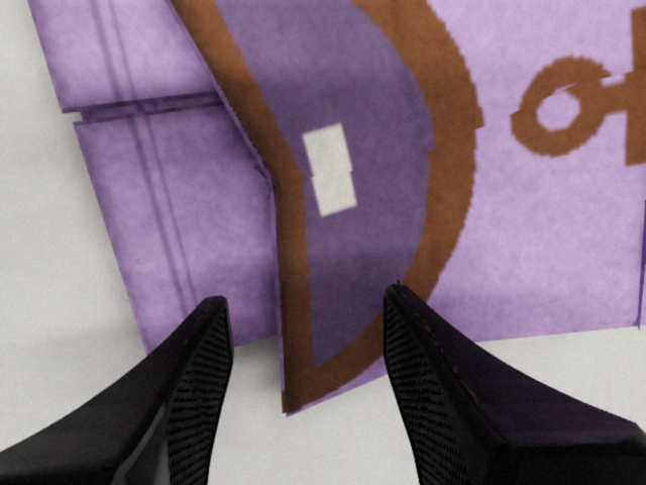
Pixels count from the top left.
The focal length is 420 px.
Left/right offset of the point at (617,322) with respect to the end effector? Reply in plain English.
Answer:
Measured left/right from the fingertips, the point at (617,322) sits 4 inches to the right.
find the forward offset of the point at (321,410) from the fingertips along the approach axis
Reply in plain English.
Answer:
Looking down the gripper's axis, the fingertips are behind the point at (321,410) by 1 inch.
Is the gap between the fingertips and the point at (645,72) smaller than 7 inches?
Answer:
yes
